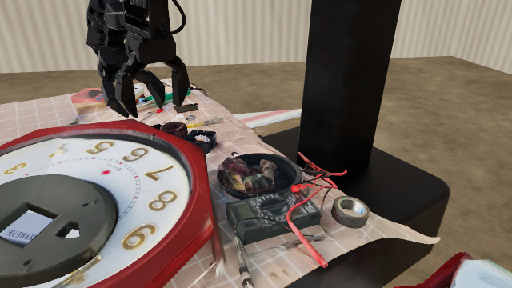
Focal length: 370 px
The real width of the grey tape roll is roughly six centimetres.
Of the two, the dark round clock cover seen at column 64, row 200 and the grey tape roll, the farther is the grey tape roll.
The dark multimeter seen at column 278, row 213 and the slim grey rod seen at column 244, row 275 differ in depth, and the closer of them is the slim grey rod.
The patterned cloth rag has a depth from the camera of sixty-two centimetres.
